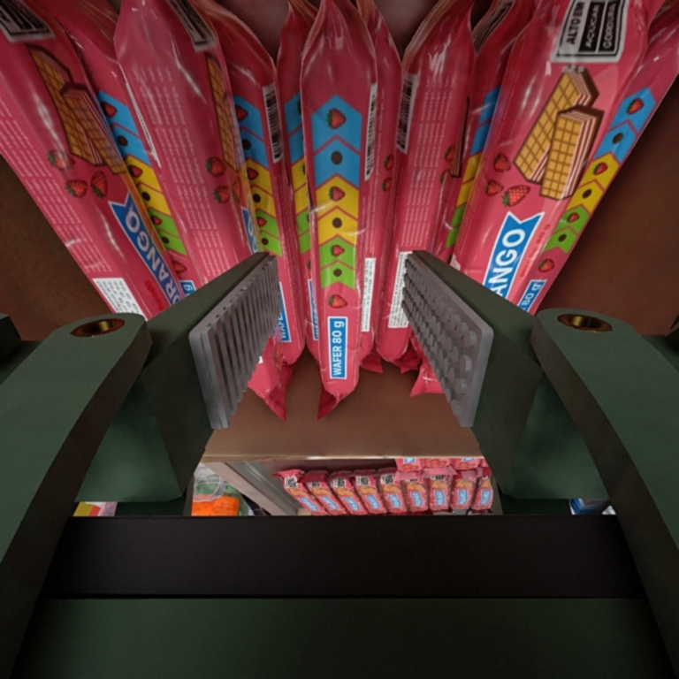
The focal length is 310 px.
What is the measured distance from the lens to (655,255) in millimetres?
147

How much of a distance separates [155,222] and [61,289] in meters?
0.060

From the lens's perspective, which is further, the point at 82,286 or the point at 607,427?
the point at 82,286

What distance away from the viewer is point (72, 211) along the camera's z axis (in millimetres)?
132

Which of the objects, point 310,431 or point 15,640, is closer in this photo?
point 15,640

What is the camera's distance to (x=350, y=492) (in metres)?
0.571

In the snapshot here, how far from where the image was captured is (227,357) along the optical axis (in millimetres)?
63

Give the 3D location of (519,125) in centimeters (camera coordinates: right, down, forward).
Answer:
(7.0, -8.3, 12.2)

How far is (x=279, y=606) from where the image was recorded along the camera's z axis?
18 millimetres

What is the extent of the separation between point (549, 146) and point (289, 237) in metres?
0.133

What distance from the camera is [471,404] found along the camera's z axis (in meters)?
0.060

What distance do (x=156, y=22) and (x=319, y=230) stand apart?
0.258 feet

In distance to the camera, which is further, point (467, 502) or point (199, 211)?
point (467, 502)

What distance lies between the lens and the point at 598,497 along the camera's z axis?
0.162 ft

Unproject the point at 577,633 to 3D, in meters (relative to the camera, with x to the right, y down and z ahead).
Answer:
(0.013, 0.016, 0.017)

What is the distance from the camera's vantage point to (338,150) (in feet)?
0.377
